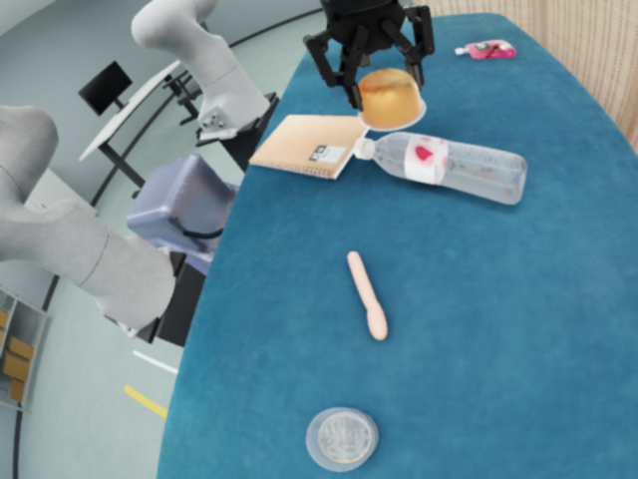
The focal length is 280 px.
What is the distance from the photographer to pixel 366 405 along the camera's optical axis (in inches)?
9.44

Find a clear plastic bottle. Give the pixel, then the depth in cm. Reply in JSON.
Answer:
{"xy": [480, 162], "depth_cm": 26.9}

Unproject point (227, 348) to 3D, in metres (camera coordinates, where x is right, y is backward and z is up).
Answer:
(-0.117, -0.331, -0.140)

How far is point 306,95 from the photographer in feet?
2.042

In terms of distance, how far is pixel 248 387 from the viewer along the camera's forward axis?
29.2cm

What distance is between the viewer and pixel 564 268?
0.734 feet

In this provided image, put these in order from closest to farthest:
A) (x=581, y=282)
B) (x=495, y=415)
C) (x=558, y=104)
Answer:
(x=495, y=415)
(x=581, y=282)
(x=558, y=104)

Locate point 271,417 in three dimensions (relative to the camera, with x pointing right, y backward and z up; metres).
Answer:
(-0.052, -0.264, -0.194)

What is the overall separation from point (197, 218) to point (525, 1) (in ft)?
4.207

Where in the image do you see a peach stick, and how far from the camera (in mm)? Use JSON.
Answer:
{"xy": [376, 322], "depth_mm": 267}

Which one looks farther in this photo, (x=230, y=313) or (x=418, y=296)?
(x=230, y=313)

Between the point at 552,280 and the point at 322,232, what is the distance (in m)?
0.291

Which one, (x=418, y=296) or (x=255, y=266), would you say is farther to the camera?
(x=255, y=266)

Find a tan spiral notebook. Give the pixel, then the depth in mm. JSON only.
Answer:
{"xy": [284, 150], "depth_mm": 504}

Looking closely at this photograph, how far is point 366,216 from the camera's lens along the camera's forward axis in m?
0.363

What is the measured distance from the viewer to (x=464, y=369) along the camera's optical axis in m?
0.223

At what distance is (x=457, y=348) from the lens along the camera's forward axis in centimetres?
23.7

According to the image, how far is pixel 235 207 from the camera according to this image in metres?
0.479

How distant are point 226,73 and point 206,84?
5.3 cm

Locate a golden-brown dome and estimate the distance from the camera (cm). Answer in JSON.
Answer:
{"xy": [394, 89], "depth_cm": 26.3}

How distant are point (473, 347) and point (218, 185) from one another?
2.188 feet
